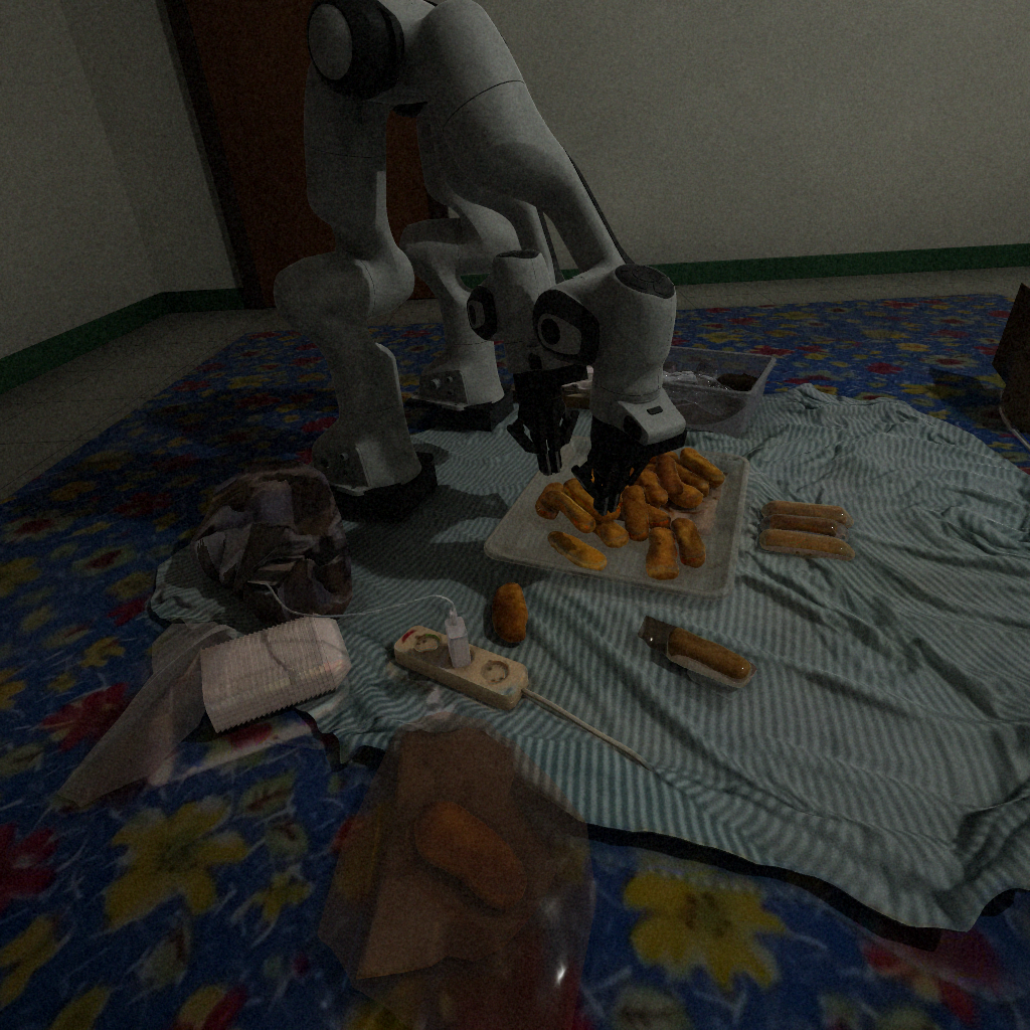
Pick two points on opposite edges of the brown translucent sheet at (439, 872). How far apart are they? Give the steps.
Actual span ~ 24.2 cm
Opposite edges: (340, 853), (596, 903)
Span in pixels = sqrt((596 - 340)**2 + (903 - 853)**2) = 261 px
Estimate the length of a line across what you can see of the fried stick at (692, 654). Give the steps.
Actual span ~ 14.3 cm
Opposite edges: (640, 627), (747, 684)
Span in pixels = sqrt((747 - 640)**2 + (684 - 627)**2) = 121 px
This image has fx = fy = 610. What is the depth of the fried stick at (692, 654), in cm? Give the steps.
Distance = focal length * actual span / span in pixels = 610 * 14.3 / 121 = 72.1 cm
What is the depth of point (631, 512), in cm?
101.1
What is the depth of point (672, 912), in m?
0.529
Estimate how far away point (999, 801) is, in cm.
59.4
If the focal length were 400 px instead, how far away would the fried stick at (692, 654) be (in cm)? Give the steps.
Distance = focal length * actual span / span in pixels = 400 * 14.3 / 121 = 47.3 cm
